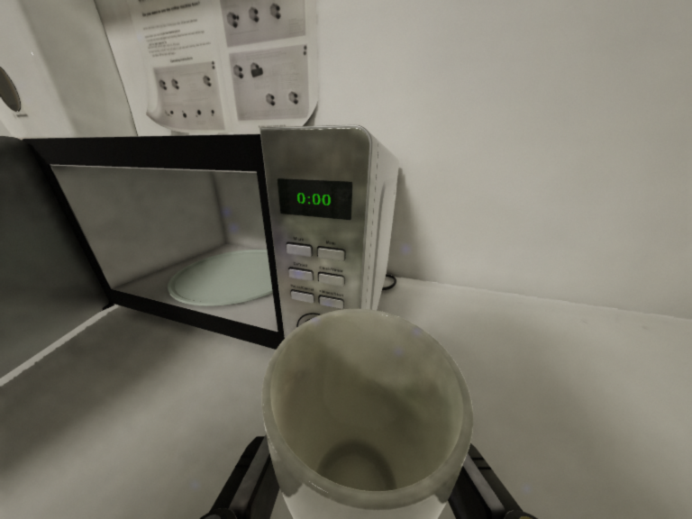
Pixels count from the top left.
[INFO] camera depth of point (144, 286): 33.2cm
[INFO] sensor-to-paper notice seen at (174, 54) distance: 43.8cm
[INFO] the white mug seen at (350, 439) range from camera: 13.1cm
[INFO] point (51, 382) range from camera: 23.5cm
